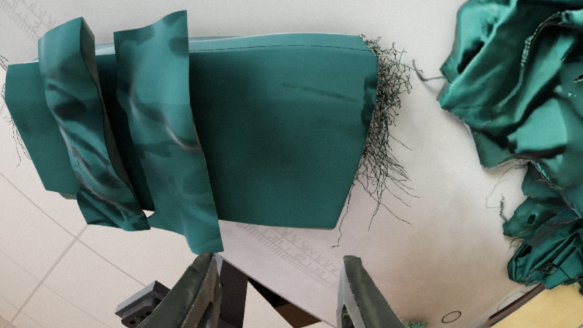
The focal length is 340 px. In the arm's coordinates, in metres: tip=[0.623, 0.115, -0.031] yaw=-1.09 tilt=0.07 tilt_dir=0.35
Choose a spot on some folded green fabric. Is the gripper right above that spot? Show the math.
Folded green fabric: at (286, 165)
Spot straight below the gripper: (281, 160)
Error right in the image ≈ 0.002 m
Error up in the image ≈ -0.003 m
Image right, in the arm's axes = (cos(yaw), sin(yaw)) = (cos(-1.09), sin(-1.09)) = (0.462, -0.887)
Image up, in the arm's axes = (-sin(yaw), cos(yaw)) = (0.887, 0.462)
Move = error right × image right + error up × image up = 0.002 × (0.462, -0.887) + (-0.003) × (0.887, 0.462) = (-0.002, -0.003) m
Target = tip + move = (0.623, 0.115) + (-0.002, -0.003) = (0.621, 0.112) m
Length of the move = √((-0.002)² + (-0.003)²) = 0.004 m
Lined up (within 0.02 m)? 0.004 < 0.02, so yes
